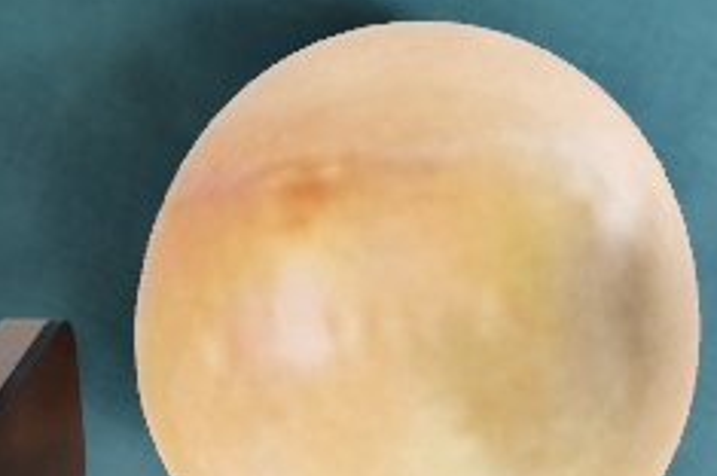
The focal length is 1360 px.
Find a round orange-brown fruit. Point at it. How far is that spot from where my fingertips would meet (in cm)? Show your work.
Where the fingertips would meet: at (437, 382), depth ≈ 15.5 cm
Round orange-brown fruit: at (434, 233), depth ≈ 15.0 cm
Ahead = object depth - fingertip depth = 15.0 - 15.5 = -0.5 cm
Right of the fingertips ≈ 0.0 cm
Down from the fingertips ≈ -1.7 cm
Distance = √(ahead² + right² + down²) = √((-0.5)² + 0.0² + (-1.7)²) = 1.8 cm
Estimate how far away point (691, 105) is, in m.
0.21
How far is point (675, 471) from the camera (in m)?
0.23
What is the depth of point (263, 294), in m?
0.15
